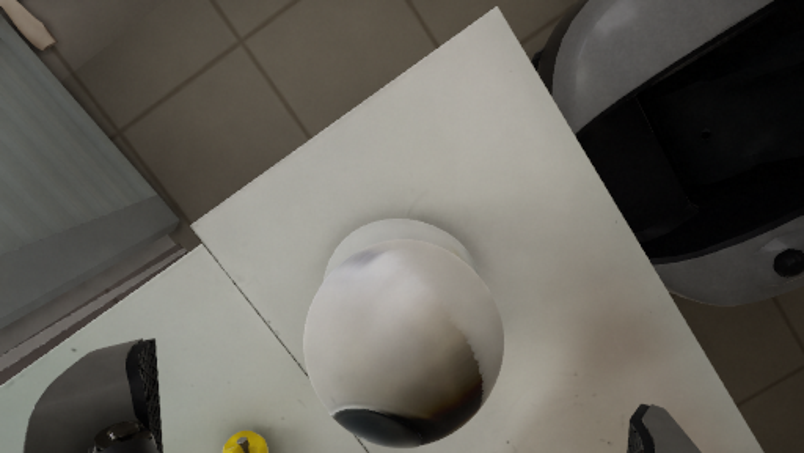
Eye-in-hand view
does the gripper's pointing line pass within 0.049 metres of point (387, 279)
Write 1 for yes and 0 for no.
1
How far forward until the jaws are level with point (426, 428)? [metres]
Looks like 0.033 metres.
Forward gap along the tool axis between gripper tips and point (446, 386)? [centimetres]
Approx. 3.0 centimetres.
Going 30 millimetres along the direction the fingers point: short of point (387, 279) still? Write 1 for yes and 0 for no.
1
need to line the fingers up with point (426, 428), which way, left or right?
I'd say right.
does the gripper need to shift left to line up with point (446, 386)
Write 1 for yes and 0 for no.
0
